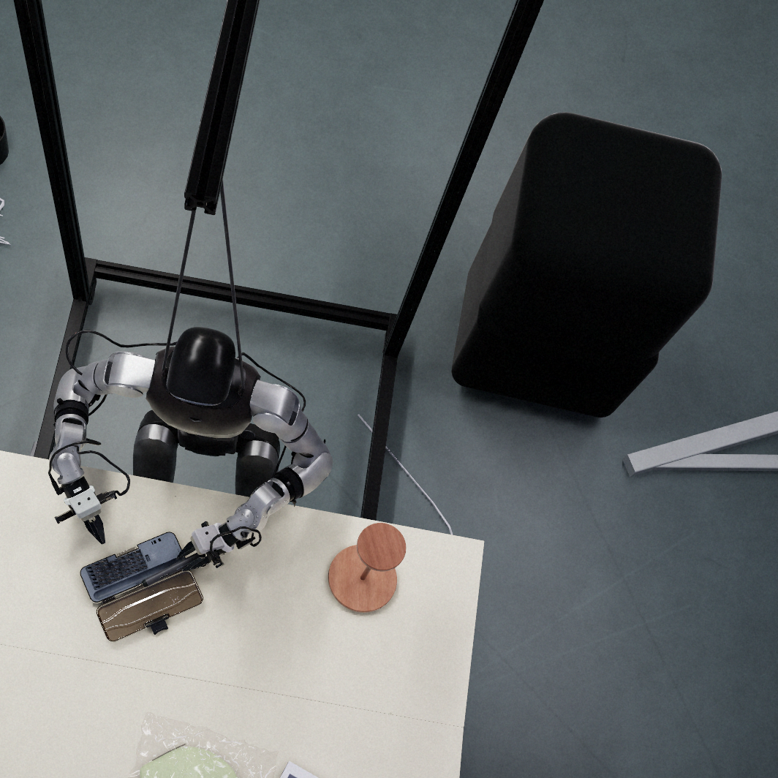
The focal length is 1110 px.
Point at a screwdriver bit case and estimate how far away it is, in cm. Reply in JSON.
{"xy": [158, 554], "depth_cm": 227.7}
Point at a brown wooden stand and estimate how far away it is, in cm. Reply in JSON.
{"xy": [361, 579], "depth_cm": 230.7}
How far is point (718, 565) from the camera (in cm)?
325.6
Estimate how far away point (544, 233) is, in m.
2.626
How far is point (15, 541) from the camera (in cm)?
227.3
